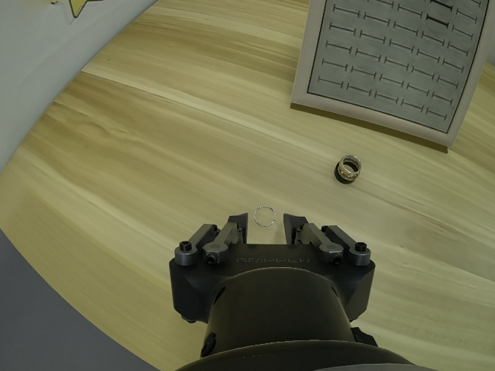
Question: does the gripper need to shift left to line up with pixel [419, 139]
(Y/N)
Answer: N.

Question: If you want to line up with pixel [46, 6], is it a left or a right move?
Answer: Hmm, left.

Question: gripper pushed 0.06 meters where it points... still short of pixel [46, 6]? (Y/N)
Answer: N.

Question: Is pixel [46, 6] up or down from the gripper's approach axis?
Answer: The gripper should go up.

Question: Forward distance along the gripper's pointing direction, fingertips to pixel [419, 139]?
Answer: About 2.4 inches.

